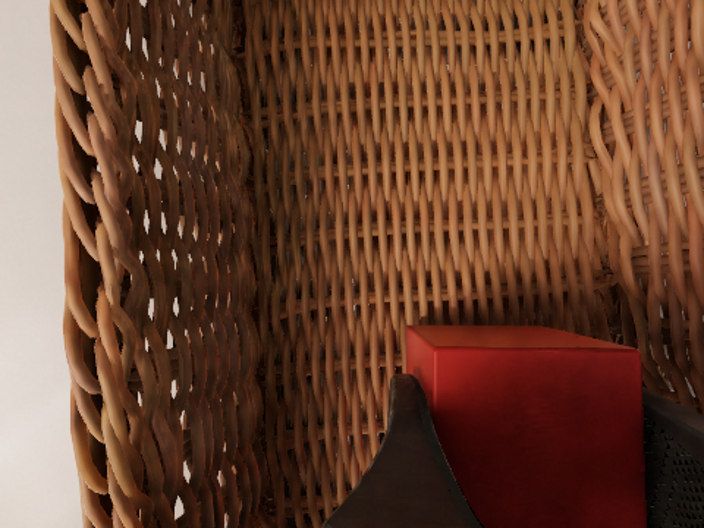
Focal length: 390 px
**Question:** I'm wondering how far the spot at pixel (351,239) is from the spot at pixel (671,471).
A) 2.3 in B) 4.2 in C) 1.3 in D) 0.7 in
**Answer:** B)

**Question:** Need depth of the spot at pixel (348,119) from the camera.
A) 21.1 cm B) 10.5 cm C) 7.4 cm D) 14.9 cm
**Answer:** D)

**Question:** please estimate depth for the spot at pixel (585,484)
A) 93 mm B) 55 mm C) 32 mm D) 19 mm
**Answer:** A)

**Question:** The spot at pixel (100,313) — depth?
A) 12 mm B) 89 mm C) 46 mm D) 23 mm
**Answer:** B)

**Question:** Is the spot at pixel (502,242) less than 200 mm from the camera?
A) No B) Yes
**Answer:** B)

